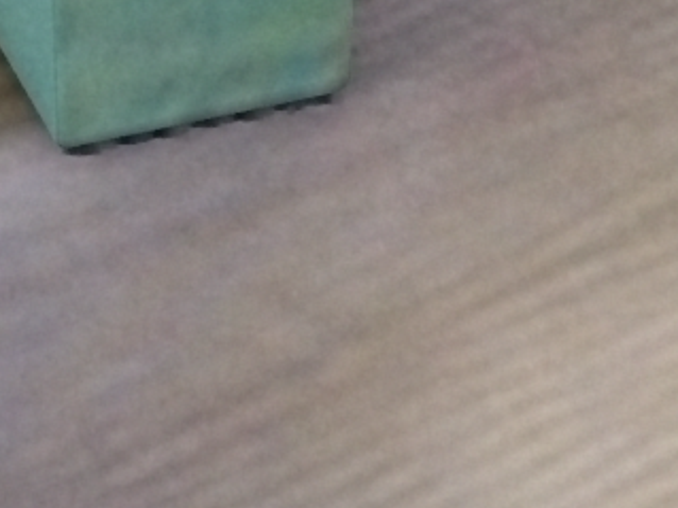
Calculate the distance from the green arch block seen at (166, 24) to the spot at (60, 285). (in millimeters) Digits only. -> 28
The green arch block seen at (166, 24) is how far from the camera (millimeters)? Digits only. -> 288
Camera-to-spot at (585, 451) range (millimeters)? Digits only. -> 260
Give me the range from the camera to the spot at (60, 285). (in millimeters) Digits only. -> 276
